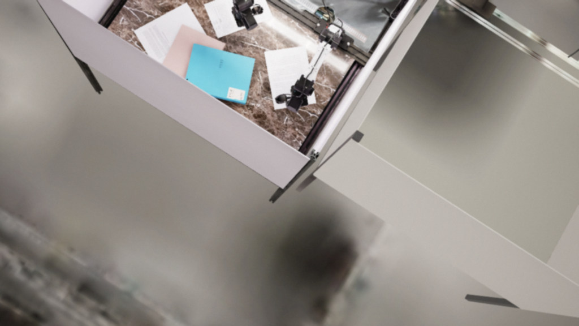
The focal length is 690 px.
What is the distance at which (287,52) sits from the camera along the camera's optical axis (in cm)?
344.7

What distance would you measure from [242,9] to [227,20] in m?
0.358

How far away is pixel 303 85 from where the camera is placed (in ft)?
9.996

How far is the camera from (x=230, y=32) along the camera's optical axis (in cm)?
343.1

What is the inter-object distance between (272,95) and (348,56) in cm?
43.5

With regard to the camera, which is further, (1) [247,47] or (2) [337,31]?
(1) [247,47]

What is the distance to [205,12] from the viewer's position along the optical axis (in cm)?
343.5

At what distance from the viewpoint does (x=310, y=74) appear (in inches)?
119.82

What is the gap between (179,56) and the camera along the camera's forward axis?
3377 mm

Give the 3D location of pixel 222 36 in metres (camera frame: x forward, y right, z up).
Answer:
(3.424, -0.331, 0.624)

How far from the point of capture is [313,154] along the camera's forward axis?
95.90 inches

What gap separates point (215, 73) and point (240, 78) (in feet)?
0.402

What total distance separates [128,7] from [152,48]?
24.1 cm

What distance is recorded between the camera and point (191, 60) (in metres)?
3.352

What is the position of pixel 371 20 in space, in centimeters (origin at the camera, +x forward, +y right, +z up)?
(351.8, 41.8, 72.5)
